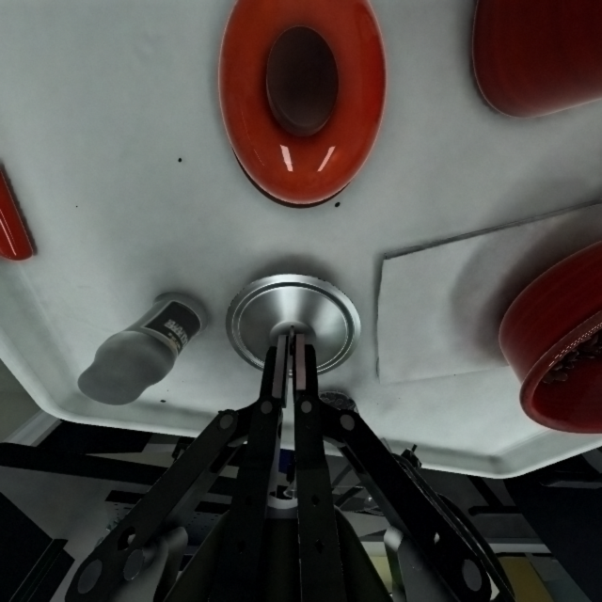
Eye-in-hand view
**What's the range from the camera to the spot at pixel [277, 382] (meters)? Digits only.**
0.095

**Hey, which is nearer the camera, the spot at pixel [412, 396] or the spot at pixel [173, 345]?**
spot at pixel [173, 345]

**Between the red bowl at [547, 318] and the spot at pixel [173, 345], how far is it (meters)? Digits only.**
0.231

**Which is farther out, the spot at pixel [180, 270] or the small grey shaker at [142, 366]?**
spot at pixel [180, 270]

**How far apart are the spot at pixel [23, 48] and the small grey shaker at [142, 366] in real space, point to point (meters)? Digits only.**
0.153

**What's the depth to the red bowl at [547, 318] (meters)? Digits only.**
0.106

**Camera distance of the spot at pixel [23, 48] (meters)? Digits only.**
0.079

